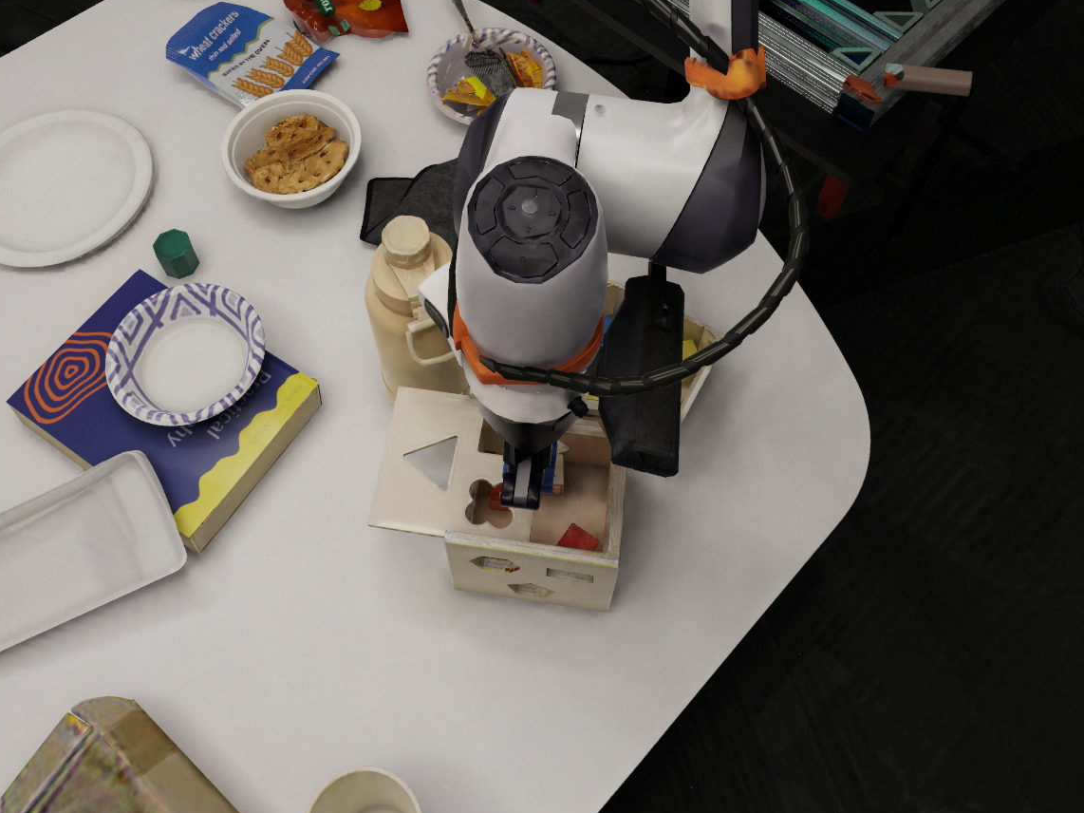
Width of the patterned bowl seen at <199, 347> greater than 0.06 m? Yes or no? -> yes
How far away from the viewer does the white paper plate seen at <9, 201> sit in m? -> I'd estimate 1.22 m.
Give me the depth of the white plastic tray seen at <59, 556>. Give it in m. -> Depth: 0.97 m.
